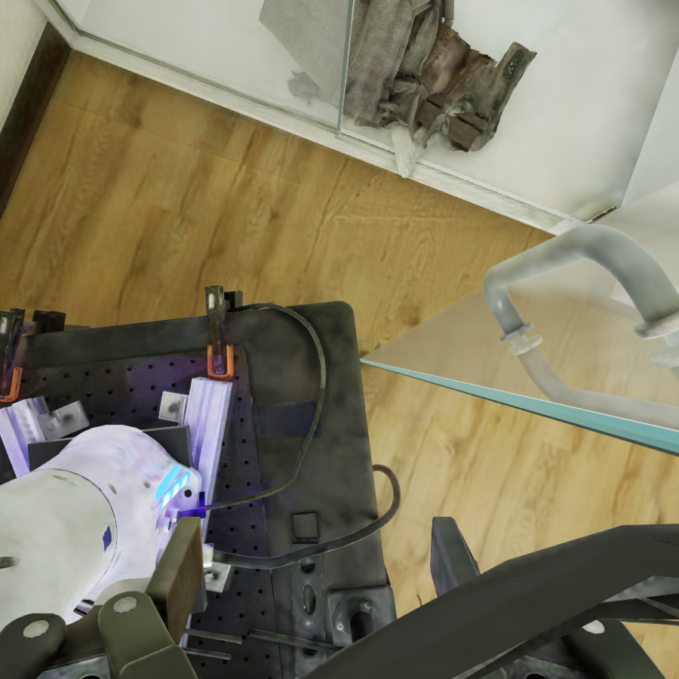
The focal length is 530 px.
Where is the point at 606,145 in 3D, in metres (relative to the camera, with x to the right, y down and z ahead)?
(0.716, -0.520, 1.419)

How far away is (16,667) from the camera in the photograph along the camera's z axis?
10.6 cm

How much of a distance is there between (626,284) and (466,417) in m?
1.180

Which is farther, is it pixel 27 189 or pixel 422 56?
pixel 27 189

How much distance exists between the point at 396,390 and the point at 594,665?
1292 mm

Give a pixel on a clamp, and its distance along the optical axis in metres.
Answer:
[5,362], 0.595 metres

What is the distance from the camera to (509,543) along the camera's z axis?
140.3cm

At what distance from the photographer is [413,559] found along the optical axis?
4.564 feet

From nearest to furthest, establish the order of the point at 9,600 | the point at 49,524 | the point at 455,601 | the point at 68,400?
the point at 455,601, the point at 9,600, the point at 49,524, the point at 68,400

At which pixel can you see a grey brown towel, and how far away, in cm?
(397, 29), 118.6 cm

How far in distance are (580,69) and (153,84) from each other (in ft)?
3.770

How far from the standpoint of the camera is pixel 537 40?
55.77 inches

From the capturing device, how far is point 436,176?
55.17 inches

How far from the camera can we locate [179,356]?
0.628 meters

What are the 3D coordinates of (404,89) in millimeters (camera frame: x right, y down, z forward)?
(152, -585, 1220)

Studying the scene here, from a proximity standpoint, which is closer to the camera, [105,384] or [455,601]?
[455,601]

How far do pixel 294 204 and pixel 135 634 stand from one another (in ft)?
4.436

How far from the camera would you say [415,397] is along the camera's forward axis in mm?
1399

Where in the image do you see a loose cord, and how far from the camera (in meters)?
(233, 310), 0.657 meters

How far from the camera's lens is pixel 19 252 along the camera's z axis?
4.467ft
